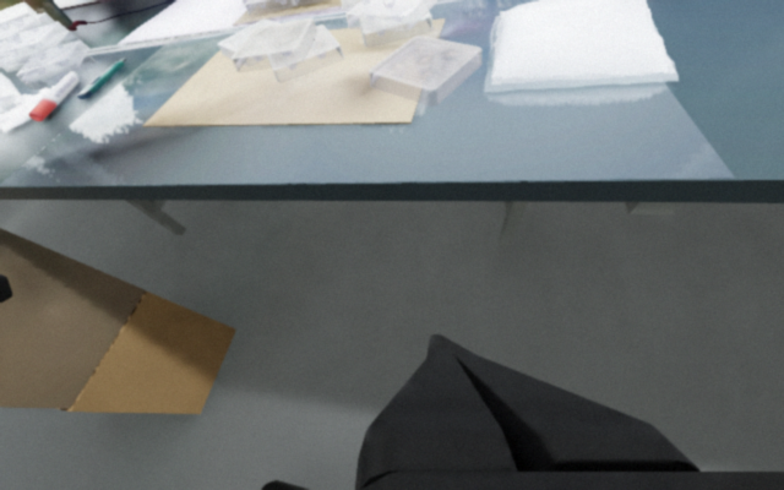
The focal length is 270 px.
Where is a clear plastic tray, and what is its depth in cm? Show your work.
Location: (413, 66)
Edges: (379, 62), (466, 78)
Size in the image = √((466 - 379)² + (78 - 62)²) = 88 px
True size ≈ 10.8 cm
Distance = focal length · true size / size in the image = 270 · 10.8 / 88 = 33.1 cm
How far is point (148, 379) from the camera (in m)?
0.719
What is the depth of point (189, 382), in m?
0.833
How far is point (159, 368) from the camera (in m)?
0.745
